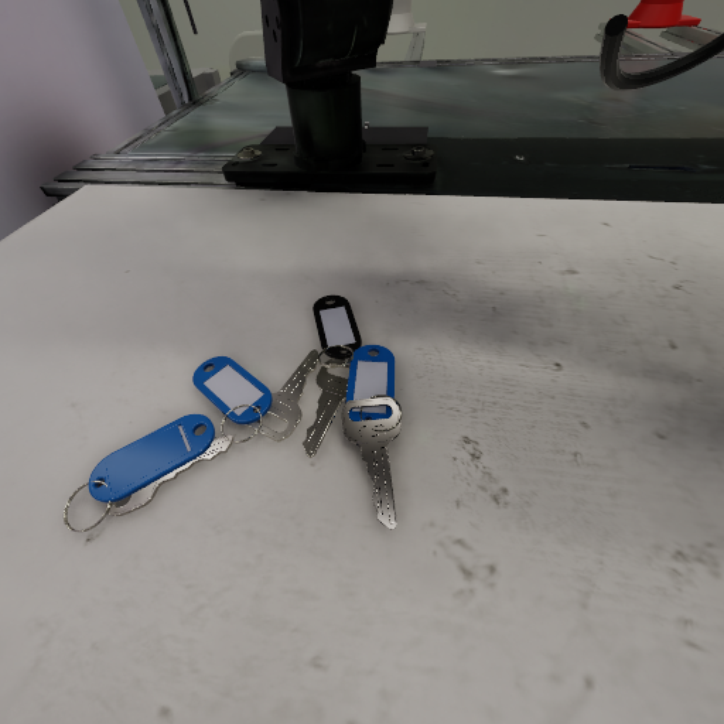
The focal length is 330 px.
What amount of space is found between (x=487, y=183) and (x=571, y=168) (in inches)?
3.26

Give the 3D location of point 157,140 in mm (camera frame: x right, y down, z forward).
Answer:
(-260, -277, 403)

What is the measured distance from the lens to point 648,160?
311 millimetres

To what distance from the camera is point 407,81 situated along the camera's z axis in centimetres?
53.9

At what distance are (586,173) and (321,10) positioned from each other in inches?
9.84

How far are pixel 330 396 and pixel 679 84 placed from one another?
0.68m

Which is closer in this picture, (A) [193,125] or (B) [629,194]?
(B) [629,194]

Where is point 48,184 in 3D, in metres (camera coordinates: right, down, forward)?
(-0.332, -0.185, 0.334)

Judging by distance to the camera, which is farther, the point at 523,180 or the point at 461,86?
the point at 461,86

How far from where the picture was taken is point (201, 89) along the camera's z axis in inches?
25.86

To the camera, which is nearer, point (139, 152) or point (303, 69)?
point (303, 69)

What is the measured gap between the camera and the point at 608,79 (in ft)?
0.40

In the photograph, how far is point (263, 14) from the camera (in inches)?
8.82

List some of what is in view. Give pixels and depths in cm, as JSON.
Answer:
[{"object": "key", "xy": [361, 402], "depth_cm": 14.5}]

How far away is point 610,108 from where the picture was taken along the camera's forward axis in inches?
16.32

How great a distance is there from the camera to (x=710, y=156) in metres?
0.31

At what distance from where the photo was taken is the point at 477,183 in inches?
11.62

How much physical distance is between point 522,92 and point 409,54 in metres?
0.35
